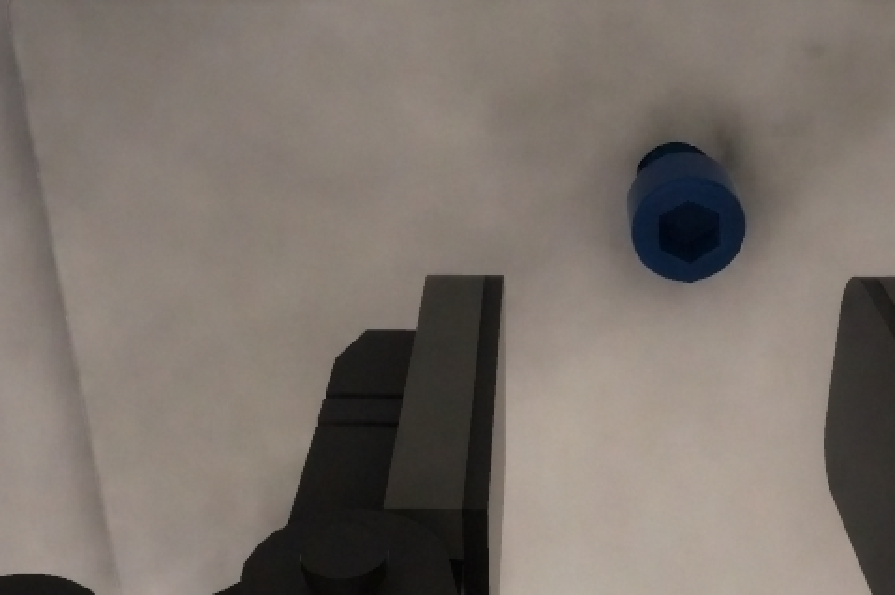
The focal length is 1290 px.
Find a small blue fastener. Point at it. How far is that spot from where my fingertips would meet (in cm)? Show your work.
Where the fingertips would meet: pixel (676, 403), depth ~ 11.3 cm
Small blue fastener: pixel (665, 208), depth ~ 13.7 cm
Forward = object depth - fingertip depth = 13.7 - 11.3 = 2.4 cm
Right of the fingertips ~ 0.2 cm
Down from the fingertips ~ -1.9 cm
Straight-line distance = sqrt(forward**2 + right**2 + down**2) = sqrt(2.4**2 + 0.2**2 + (-1.9)**2) = 3.1 cm
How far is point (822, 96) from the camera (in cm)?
14.6
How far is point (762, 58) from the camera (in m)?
0.144
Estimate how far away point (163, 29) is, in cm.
14.3
